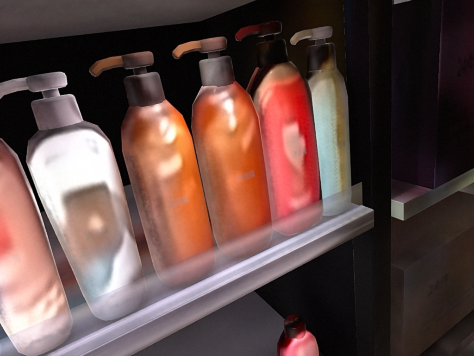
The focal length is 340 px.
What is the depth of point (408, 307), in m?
0.58
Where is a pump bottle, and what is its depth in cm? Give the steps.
Pixel: (60, 163)
Opposite edges: (37, 74), (121, 286)
Size in the image = sqrt((121 - 37)**2 + (286 - 74)**2) = 228 px
True size ~ 19.0 cm
Distance from the camera = focal length * true size / size in the image = 340 * 19.0 / 228 = 28.3 cm
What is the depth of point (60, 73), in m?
0.27
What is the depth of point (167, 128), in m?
0.31
